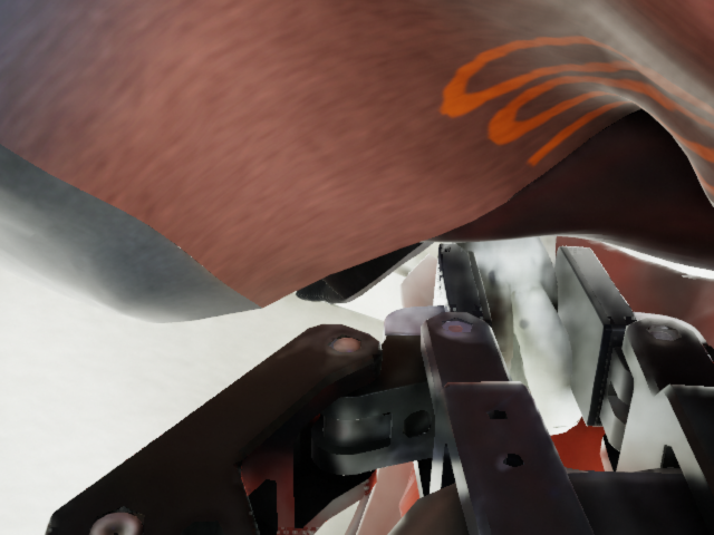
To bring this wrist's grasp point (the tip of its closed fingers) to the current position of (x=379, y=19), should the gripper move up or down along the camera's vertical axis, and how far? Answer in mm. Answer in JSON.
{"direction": "up", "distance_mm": 40}

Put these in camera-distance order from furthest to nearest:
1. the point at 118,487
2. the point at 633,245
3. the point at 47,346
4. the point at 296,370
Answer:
the point at 47,346
the point at 633,245
the point at 296,370
the point at 118,487

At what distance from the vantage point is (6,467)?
12.95 inches

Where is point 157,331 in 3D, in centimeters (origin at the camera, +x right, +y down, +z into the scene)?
(-10.5, 3.4, 41.1)

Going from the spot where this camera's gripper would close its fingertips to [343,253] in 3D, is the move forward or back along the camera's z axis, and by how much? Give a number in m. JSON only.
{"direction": "back", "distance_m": 0.018}

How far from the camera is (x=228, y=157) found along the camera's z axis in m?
0.133

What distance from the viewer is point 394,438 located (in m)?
0.125

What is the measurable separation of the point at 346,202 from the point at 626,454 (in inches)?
2.51

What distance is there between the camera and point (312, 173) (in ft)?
0.449

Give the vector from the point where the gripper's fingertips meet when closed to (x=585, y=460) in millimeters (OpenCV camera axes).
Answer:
(19, 41, 8)

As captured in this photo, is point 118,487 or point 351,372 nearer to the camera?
point 118,487

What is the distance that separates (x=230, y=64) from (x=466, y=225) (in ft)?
0.177

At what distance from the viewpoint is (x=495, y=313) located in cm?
15.6

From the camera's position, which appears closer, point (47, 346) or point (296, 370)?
point (296, 370)

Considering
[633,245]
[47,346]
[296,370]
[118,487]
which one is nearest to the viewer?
[118,487]

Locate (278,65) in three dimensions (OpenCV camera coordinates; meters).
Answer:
(-0.012, -0.031, 0.121)

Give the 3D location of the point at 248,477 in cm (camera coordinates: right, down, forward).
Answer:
(-1.4, 2.7, 10.0)

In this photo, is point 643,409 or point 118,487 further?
point 643,409

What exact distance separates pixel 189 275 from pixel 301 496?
0.174ft

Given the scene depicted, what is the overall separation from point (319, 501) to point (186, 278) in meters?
0.056

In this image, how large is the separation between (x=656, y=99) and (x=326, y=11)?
48 millimetres

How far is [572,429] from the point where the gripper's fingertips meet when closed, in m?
0.040

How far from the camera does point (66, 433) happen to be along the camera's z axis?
351 mm

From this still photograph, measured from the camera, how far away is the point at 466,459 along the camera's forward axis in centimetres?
9.0

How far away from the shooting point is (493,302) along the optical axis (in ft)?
0.515

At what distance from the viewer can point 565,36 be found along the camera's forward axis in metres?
0.097

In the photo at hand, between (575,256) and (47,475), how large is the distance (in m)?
0.264
